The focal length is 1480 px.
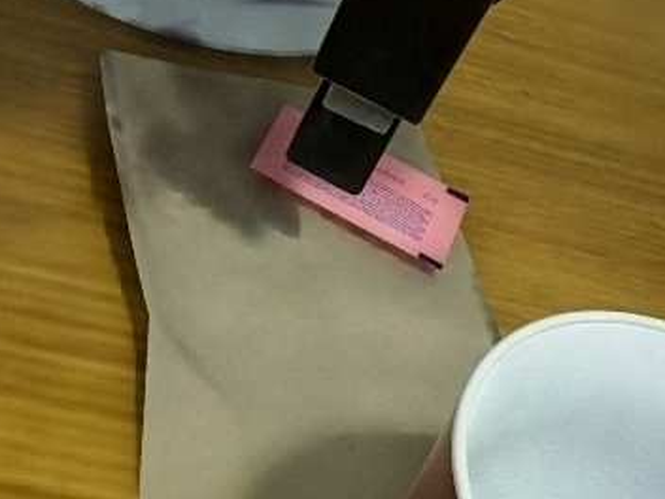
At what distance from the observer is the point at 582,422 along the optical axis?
30.9 centimetres

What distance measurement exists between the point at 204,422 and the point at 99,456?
1.11 inches

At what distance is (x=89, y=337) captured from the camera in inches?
14.12

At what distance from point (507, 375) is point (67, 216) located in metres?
0.146

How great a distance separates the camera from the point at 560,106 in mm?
494

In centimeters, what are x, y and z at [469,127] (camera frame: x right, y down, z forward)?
(4.3, -3.8, 46.9)

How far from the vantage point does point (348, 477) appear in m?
0.355

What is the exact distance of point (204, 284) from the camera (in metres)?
0.376

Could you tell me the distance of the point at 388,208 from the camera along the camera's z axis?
420mm

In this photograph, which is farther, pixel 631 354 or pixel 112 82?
pixel 112 82

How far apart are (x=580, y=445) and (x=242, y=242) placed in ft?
0.378

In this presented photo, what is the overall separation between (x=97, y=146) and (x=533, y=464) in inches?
6.13

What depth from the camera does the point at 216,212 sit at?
0.391 m

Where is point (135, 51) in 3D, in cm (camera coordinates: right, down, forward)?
(-5.8, -5.8, 43.4)

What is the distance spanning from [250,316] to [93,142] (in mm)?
69

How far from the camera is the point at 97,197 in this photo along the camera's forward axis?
39.0 cm

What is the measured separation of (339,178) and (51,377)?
0.287 ft

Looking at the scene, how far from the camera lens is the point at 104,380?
0.352m

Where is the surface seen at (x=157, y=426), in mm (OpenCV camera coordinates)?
(-41, 41, 343)
